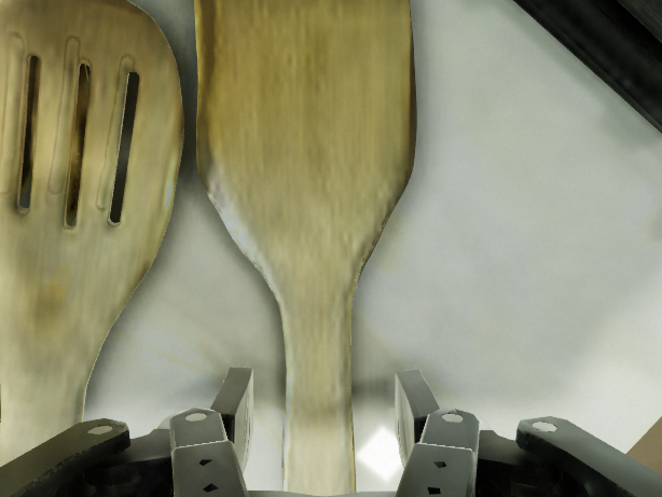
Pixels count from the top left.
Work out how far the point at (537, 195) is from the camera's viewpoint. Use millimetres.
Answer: 180
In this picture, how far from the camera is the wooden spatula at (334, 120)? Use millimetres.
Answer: 170
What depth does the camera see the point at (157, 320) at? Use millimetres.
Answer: 183
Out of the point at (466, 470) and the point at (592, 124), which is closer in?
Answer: point at (466, 470)
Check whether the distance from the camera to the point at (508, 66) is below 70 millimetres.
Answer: no
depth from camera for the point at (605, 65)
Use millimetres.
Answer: 172
